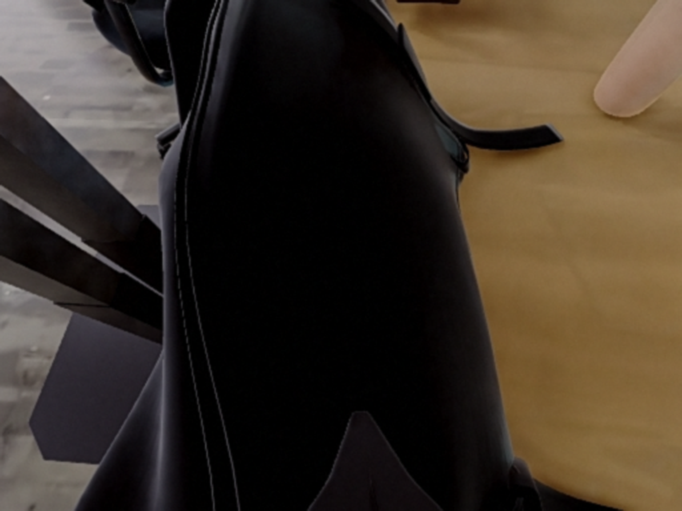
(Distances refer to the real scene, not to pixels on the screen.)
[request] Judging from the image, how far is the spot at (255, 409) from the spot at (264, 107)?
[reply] 11.1 cm
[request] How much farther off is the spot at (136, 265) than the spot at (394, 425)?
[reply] 46.4 cm
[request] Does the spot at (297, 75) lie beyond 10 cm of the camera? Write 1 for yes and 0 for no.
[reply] 1
